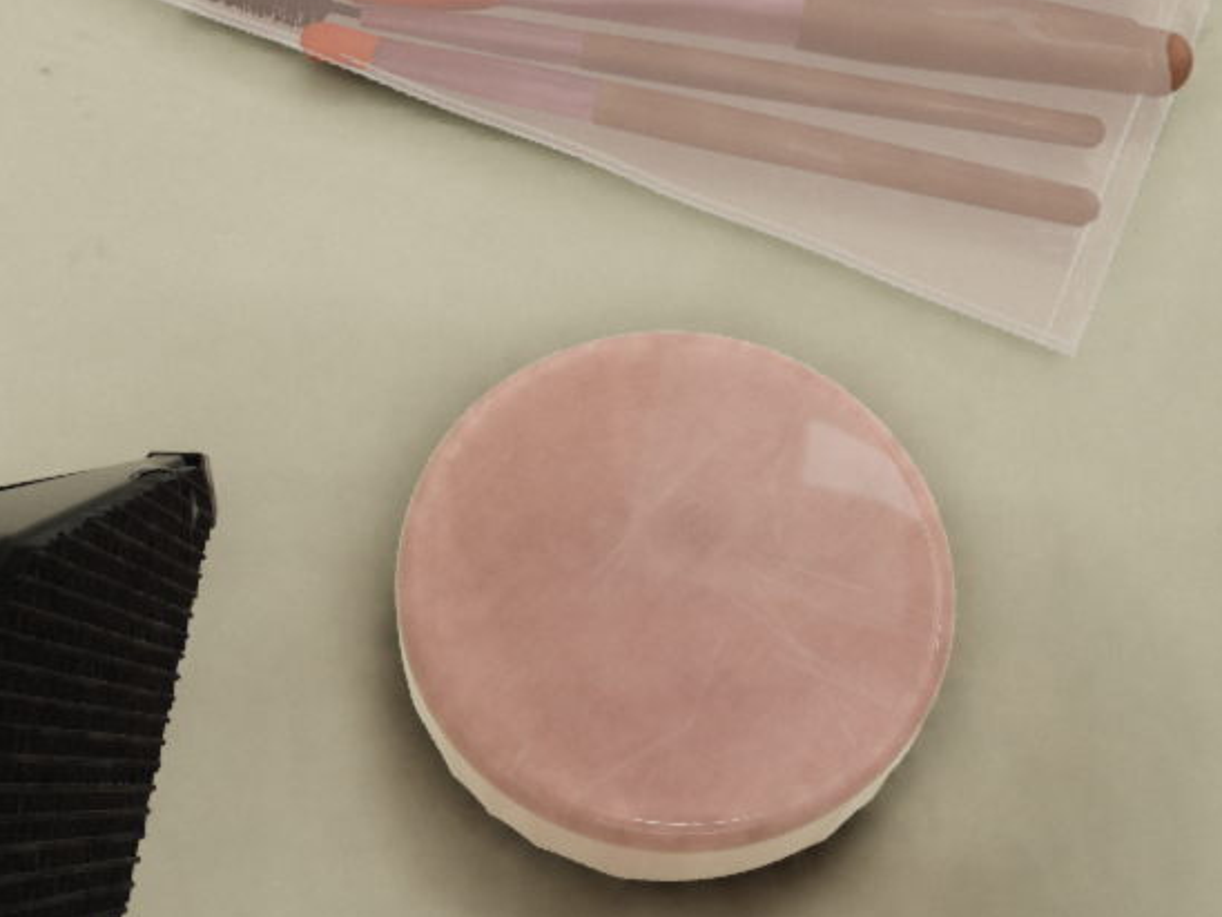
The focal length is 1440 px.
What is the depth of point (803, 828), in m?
0.131
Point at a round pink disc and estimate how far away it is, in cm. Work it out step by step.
Location: (739, 594)
Opposite edges: (399, 626), (954, 584)
Size in pixels = sqrt((954 - 399)**2 + (626 - 584)**2) = 557 px
Actual size ~ 5.3 cm
Depth = focal length * actual size / size in pixels = 1440 * 5.3 / 557 = 13.7 cm
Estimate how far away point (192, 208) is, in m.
0.175
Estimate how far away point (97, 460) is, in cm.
15.9
